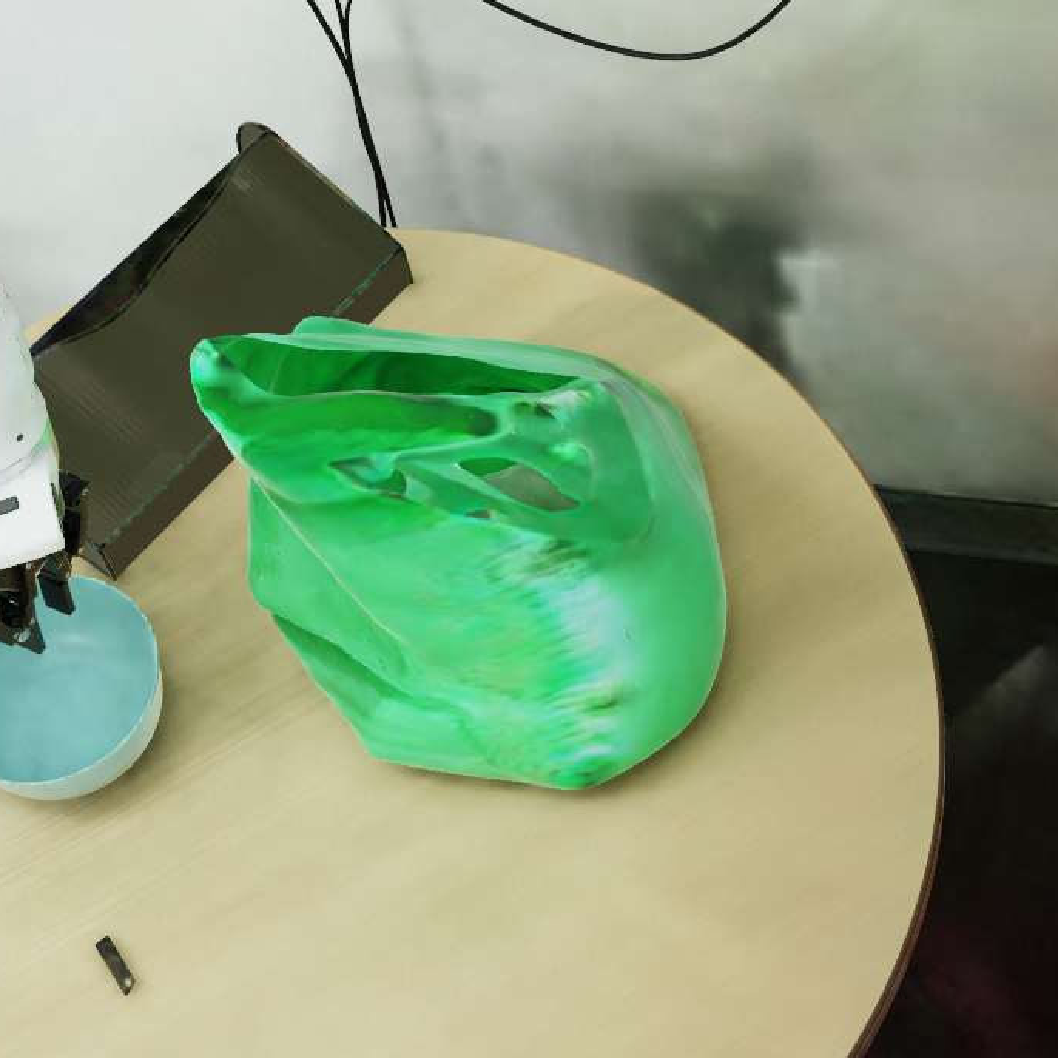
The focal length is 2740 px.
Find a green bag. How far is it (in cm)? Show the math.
Location: (514, 485)
Endpoints: (248, 528), (726, 589)
Size in pixels = √((726 - 248)² + (589 - 528)²) = 482 px
Actual size ≈ 32.7 cm
Distance from the camera = focal length · actual size / size in pixels = 2740 · 32.7 / 482 = 185.9 cm
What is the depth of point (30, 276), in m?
2.75
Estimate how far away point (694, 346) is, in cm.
207.6
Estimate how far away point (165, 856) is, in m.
1.95
